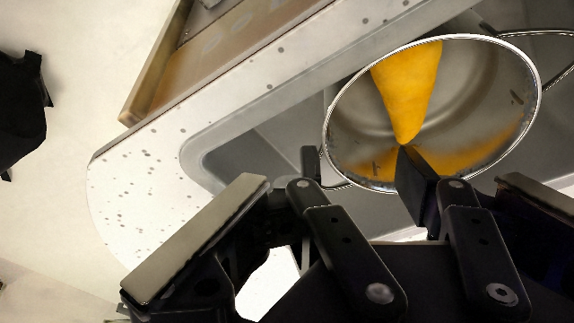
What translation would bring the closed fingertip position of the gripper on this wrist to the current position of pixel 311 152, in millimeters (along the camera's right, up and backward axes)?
(-22, 3, 16)

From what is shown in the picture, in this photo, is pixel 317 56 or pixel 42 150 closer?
pixel 317 56

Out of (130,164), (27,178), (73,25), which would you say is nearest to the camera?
(130,164)

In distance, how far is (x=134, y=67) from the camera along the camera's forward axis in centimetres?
83.0

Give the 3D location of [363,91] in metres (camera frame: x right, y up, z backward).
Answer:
(0.059, 0.053, -0.273)

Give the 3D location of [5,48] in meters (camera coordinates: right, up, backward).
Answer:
(-0.624, 0.250, -0.793)

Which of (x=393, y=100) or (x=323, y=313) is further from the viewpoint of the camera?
(x=393, y=100)

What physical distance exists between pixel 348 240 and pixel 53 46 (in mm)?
919

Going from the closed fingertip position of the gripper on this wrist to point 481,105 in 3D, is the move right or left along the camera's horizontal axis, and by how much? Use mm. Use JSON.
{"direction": "right", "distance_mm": 110}

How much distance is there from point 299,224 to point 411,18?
10.8 cm

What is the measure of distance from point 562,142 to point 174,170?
10.84 inches

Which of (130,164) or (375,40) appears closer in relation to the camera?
(375,40)

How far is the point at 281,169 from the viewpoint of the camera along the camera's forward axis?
1.048 feet

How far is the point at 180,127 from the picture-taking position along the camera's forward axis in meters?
0.214

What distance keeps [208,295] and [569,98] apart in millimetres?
271

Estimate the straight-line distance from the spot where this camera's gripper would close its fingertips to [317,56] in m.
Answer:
0.056

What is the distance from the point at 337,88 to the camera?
0.687 ft

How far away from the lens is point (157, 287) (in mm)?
76

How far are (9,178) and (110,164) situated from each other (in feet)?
3.688

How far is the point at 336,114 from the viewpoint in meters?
0.283

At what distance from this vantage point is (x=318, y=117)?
0.294m

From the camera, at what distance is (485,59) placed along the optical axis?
250 millimetres

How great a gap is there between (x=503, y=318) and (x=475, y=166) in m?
0.205

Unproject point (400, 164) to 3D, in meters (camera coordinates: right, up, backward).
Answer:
(0.052, -0.001, -0.165)

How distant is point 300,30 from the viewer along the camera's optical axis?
0.169m

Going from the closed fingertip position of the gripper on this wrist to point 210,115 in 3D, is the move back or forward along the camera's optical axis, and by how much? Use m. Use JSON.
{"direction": "forward", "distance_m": 0.033}

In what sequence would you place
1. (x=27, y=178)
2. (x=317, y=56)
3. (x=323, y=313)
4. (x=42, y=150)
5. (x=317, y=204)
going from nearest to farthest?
(x=323, y=313) → (x=317, y=204) → (x=317, y=56) → (x=42, y=150) → (x=27, y=178)
